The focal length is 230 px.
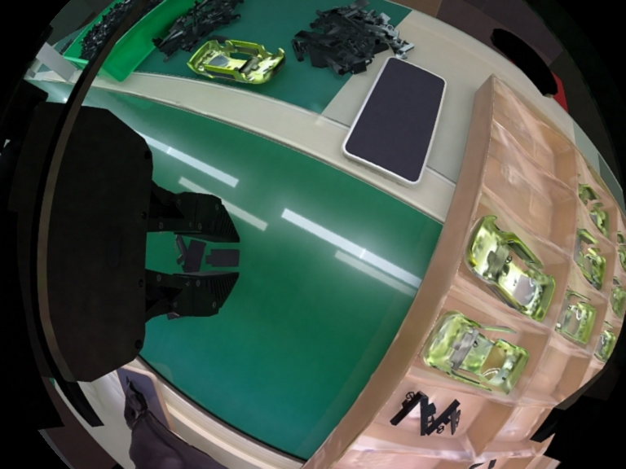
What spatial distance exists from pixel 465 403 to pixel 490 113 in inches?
11.60

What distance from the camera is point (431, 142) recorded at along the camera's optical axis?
192mm

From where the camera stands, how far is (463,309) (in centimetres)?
17.7

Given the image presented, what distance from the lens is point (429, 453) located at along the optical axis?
13.1 centimetres

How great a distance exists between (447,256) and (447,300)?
50 millimetres

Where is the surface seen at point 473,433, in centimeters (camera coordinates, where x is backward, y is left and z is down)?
(-14.1, -17.4, 21.6)

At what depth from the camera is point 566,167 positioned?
0.527 ft

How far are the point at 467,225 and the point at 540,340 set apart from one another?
0.527 ft

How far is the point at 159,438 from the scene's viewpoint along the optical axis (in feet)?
0.475

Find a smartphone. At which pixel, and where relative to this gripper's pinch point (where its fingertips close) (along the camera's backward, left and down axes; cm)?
(400, 98), offset (0.1, -17.0, -16.1)

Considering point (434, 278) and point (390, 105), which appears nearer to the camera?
point (434, 278)

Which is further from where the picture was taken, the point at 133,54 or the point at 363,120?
the point at 133,54

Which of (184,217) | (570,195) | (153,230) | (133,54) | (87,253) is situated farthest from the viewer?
(133,54)

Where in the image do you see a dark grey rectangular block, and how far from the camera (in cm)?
(215,256), 20.3 cm

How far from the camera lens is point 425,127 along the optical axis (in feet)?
0.640

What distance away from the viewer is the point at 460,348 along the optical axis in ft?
0.523

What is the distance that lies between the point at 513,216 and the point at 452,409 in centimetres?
19.0

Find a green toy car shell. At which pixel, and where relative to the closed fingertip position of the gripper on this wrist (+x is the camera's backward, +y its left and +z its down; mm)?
(495, 267), offset (36, -245, 10)

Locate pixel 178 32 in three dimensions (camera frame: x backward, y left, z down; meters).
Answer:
(-0.231, 0.218, -0.328)

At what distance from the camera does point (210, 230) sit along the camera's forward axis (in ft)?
0.498
